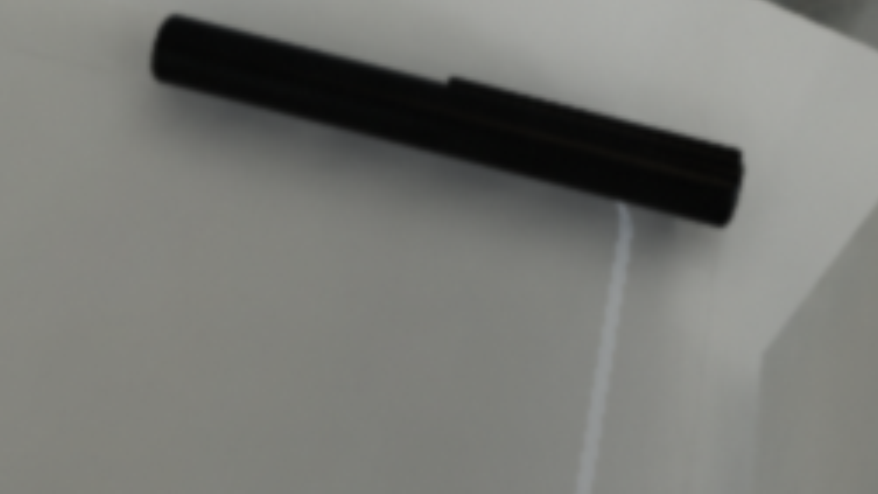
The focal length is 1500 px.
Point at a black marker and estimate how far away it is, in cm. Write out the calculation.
Location: (715, 187)
Opposite edges: (154, 41), (740, 191)
Span in pixels = √((740 - 154)² + (191 - 41)²) = 605 px
True span ≈ 7.5 cm
Distance = focal length · true span / span in pixels = 1500 · 7.5 / 605 = 18.6 cm
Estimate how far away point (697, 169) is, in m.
0.183
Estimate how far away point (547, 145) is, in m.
0.184
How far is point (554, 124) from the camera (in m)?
0.184
